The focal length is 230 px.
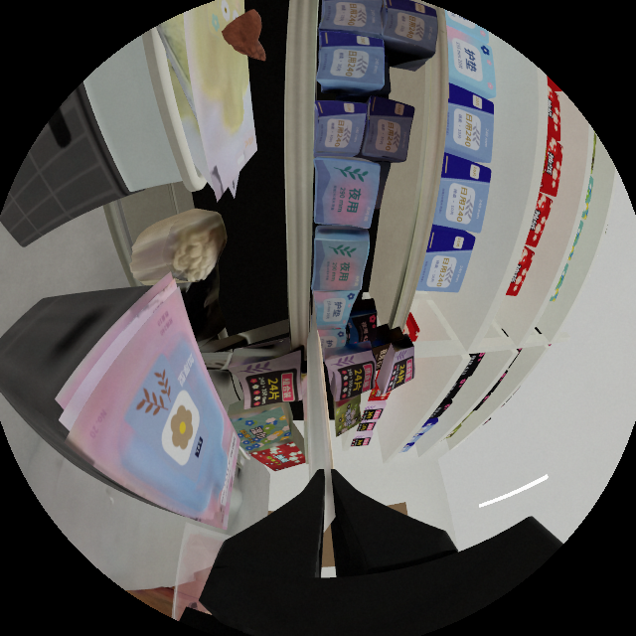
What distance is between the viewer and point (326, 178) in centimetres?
35.7

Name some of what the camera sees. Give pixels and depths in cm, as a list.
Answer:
- lilac pad pack (263, 375): 58.5 cm
- pink blue packet (157, 413): 19.0 cm

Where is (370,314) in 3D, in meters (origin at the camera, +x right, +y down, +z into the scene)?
(0.137, -0.009, 0.593)

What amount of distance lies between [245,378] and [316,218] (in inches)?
16.79

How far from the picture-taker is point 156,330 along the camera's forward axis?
0.21 metres

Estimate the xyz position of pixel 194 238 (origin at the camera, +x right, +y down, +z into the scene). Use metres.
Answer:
(-0.265, -0.169, 0.424)

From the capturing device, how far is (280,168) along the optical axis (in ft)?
2.12

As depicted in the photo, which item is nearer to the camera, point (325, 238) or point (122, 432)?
point (122, 432)

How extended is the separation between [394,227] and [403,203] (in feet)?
0.32

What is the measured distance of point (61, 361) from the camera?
126mm

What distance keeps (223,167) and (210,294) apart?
1.818 feet

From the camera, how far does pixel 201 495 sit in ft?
0.79

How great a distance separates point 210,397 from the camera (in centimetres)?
33.5

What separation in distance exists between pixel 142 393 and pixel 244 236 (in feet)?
2.40

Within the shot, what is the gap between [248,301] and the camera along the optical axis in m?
0.97

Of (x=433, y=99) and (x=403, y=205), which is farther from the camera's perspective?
(x=403, y=205)

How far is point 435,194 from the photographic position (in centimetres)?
38.9

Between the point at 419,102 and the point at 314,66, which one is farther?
the point at 419,102
